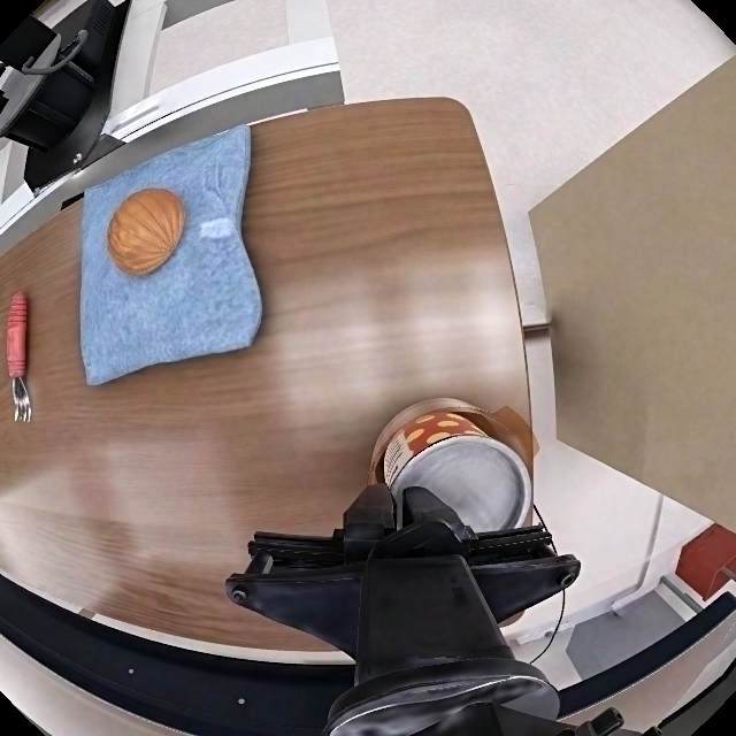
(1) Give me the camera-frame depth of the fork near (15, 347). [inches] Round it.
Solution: 7 inches
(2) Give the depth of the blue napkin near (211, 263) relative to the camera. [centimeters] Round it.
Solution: 17 centimeters
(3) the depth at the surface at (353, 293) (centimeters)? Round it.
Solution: 18 centimeters
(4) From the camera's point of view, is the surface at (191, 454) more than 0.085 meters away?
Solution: yes
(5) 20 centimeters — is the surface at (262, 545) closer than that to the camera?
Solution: yes
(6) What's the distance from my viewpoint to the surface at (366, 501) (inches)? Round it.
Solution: 5 inches
